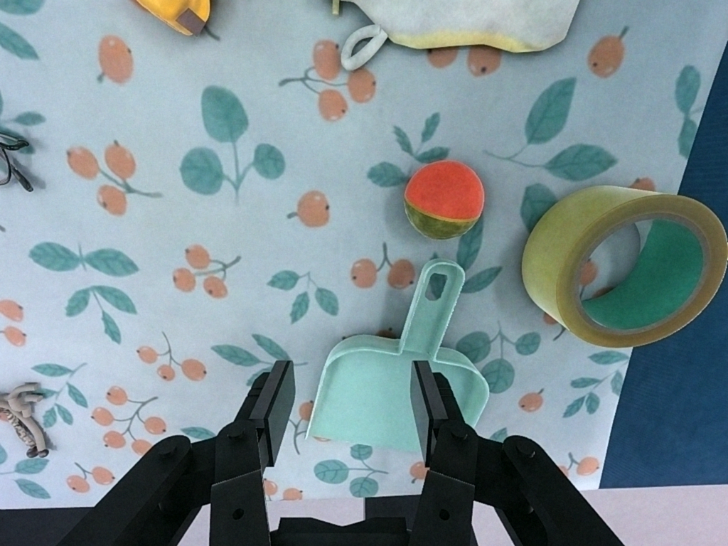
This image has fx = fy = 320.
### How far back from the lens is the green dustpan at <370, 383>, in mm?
277 mm.

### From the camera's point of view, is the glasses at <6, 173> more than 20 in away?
No.

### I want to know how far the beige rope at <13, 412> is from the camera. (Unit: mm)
283 mm.

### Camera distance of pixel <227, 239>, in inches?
9.4 in.

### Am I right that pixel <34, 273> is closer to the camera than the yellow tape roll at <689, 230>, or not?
No.

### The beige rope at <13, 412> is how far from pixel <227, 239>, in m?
0.259 m.

